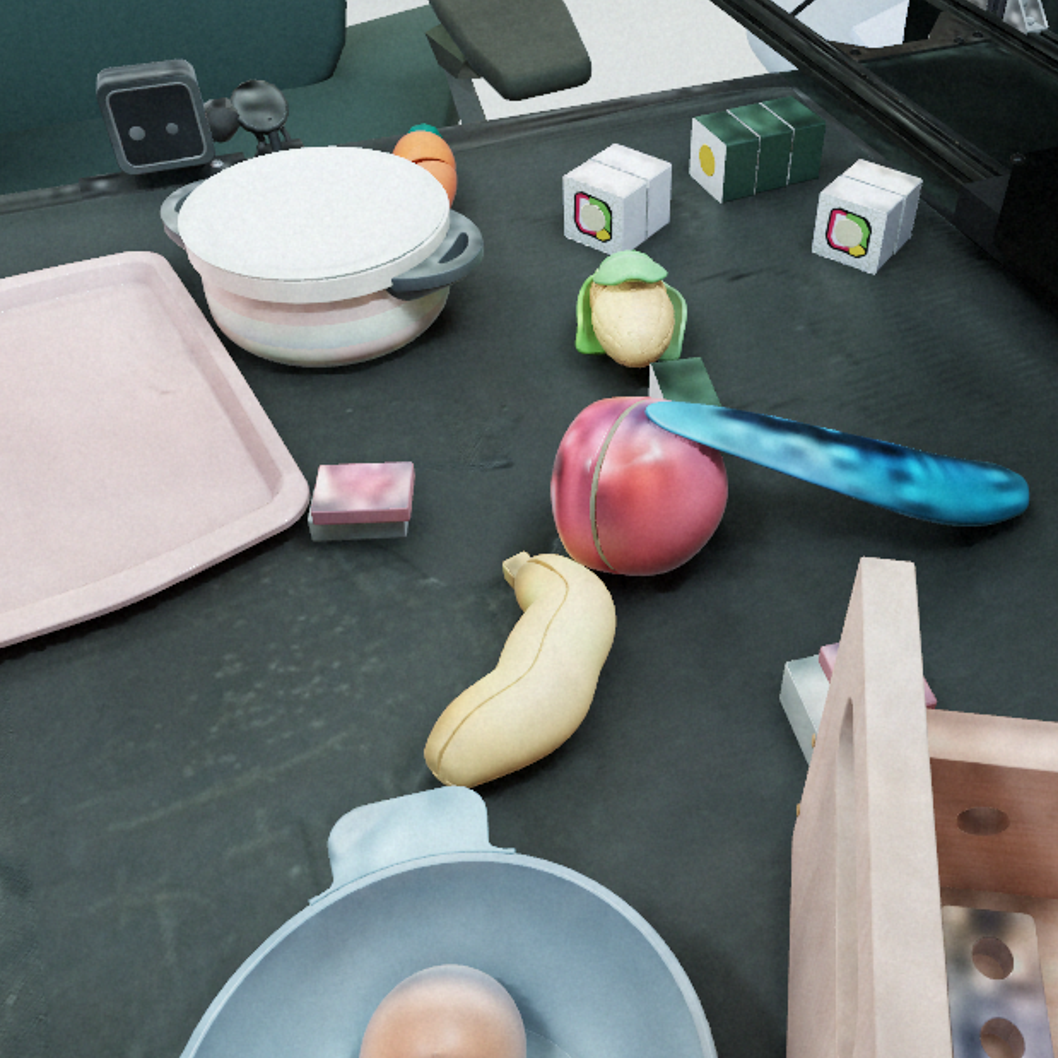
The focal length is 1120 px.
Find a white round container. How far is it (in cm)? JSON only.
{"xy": [339, 197], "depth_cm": 52.8}
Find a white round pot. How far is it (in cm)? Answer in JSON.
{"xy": [352, 320], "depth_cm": 48.9}
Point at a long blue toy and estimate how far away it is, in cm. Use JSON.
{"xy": [971, 494], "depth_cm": 43.8}
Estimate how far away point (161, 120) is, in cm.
59.8
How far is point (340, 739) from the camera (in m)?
0.368
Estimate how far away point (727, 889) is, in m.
0.336
